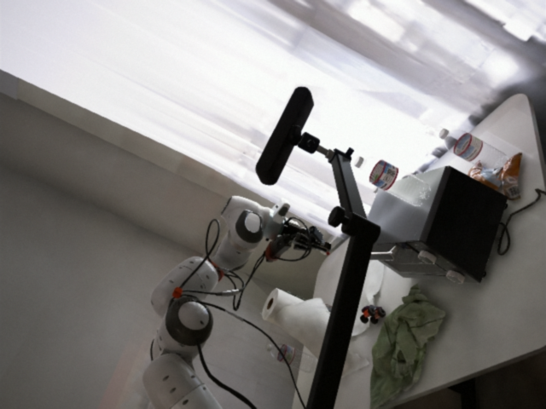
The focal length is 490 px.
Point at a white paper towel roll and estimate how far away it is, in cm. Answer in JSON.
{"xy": [289, 308], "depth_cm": 165.3}
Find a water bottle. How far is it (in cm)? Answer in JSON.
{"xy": [378, 174], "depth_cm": 116.6}
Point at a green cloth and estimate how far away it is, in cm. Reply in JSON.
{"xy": [398, 374], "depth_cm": 128.1}
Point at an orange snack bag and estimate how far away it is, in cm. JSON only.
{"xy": [511, 165], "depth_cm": 124.8}
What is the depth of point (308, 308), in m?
1.658
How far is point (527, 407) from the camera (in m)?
1.819
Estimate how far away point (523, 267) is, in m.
1.092
